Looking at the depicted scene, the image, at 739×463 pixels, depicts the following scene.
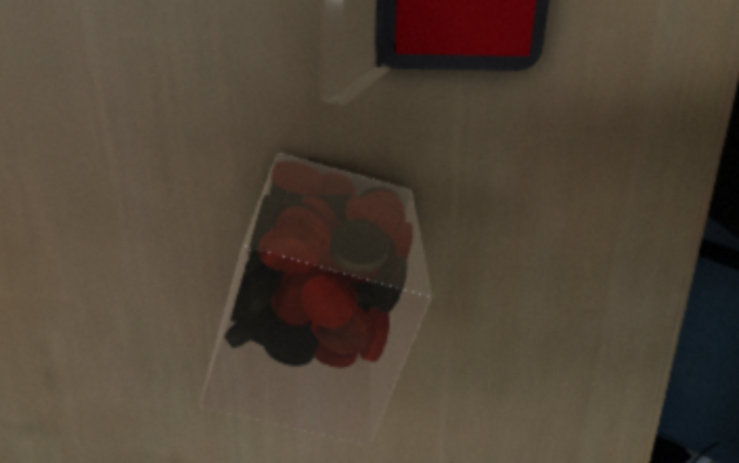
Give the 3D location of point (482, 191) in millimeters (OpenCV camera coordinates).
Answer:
(64, -23, 340)

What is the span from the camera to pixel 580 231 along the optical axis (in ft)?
1.159

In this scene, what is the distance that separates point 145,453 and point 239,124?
0.806 feet

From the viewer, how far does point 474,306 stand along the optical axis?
374 millimetres

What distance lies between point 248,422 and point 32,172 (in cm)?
20.7

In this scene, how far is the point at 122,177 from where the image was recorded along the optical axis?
13.00 inches

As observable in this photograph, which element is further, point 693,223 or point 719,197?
point 719,197

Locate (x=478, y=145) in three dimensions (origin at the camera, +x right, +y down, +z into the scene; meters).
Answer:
(0.059, -0.047, 0.328)

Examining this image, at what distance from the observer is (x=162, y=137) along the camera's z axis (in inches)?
12.63

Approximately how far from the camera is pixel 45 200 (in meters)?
0.335

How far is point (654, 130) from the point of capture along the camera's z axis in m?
0.328

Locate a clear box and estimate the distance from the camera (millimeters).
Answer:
(300, 298), 241 millimeters

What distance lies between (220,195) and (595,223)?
215 mm

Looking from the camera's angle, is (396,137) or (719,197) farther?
(719,197)

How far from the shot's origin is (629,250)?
36.0 centimetres

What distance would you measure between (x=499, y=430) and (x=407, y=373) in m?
0.080

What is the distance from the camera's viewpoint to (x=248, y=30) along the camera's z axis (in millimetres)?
298

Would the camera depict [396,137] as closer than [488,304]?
Yes
